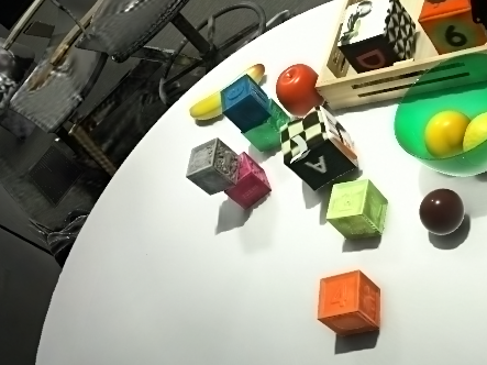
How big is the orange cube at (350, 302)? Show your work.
True span ≈ 7.5 cm
Edge pixels: (319, 302), (380, 302)
Span in pixels = 380 − 319 = 61 px
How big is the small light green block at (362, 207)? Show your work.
True span ≈ 8.0 cm
Edge pixels: (327, 212), (386, 205)
Span in pixels = √((386 − 327)² + (212 − 205)²) = 59 px
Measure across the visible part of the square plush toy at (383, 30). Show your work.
True span ≈ 12.2 cm
Edge pixels: (337, 47), (413, 20)
Span in pixels = √((413 − 337)² + (47 − 20)²) = 81 px
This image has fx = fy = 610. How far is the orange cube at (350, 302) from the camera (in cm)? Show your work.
Depth = focal length × true span ÷ span in pixels = 610 × 7.5 ÷ 61 = 75.0 cm
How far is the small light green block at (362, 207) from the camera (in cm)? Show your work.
Depth = focal length × true span ÷ span in pixels = 610 × 8.0 ÷ 59 = 82.7 cm
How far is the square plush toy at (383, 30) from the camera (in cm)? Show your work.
Depth = focal length × true span ÷ span in pixels = 610 × 12.2 ÷ 81 = 91.9 cm
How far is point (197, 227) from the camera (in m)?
1.013
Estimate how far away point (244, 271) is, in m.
0.898
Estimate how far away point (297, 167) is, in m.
0.841
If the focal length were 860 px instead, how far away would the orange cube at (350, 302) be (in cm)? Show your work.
Depth = focal length × true span ÷ span in pixels = 860 × 7.5 ÷ 61 = 105.7 cm
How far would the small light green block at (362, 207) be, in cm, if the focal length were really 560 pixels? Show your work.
Depth = focal length × true span ÷ span in pixels = 560 × 8.0 ÷ 59 = 75.9 cm
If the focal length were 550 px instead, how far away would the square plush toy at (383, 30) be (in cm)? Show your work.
Depth = focal length × true span ÷ span in pixels = 550 × 12.2 ÷ 81 = 82.8 cm
